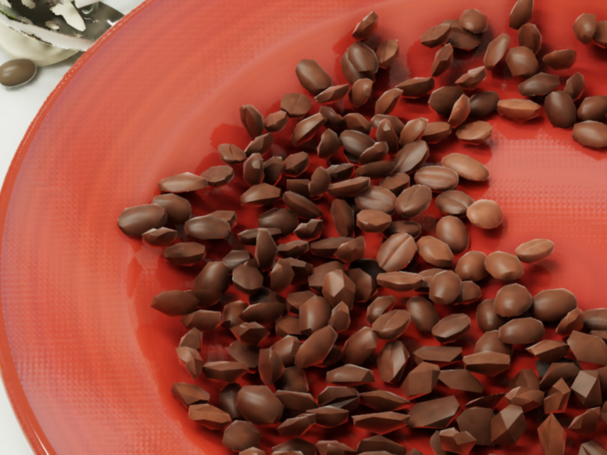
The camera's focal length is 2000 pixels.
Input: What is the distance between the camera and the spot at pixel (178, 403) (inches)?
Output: About 17.4 in.
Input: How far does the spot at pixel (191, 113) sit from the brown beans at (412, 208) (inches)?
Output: About 2.5 in.
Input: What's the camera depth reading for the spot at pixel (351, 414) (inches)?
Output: About 17.7 in.
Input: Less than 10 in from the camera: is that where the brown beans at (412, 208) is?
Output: No.
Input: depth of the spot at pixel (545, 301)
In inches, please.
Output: About 18.2 in.
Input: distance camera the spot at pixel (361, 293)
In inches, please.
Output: About 18.5 in.
